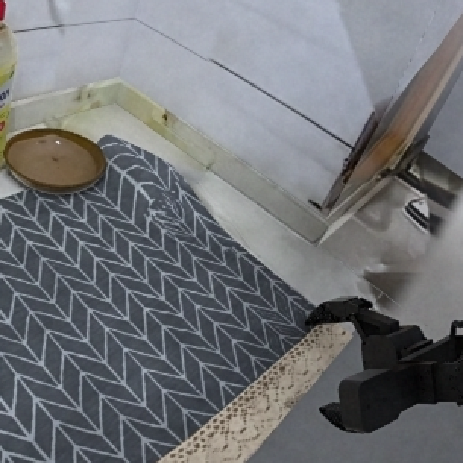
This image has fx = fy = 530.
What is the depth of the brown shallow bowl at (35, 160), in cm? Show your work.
Real size ≈ 13.7 cm
Edges: (4, 160), (105, 160)
Size in pixels = 105 − 4 = 101 px
Depth = focal length × real size / size in pixels = 530 × 13.7 / 101 = 71.9 cm
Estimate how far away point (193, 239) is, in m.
0.68
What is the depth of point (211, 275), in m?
0.64
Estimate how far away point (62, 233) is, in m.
0.62
